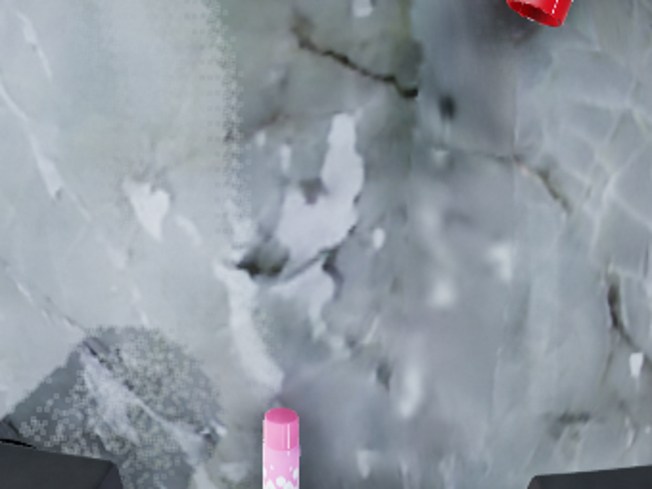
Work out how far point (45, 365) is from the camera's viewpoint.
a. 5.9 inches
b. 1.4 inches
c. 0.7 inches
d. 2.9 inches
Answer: a
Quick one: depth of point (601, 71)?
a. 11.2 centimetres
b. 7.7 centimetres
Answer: a
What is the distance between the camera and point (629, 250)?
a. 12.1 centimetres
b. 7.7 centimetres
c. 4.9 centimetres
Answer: a
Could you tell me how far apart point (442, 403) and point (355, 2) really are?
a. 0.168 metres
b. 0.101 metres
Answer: b
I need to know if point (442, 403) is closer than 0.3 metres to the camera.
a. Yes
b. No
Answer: a
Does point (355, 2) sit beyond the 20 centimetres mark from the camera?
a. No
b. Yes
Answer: a
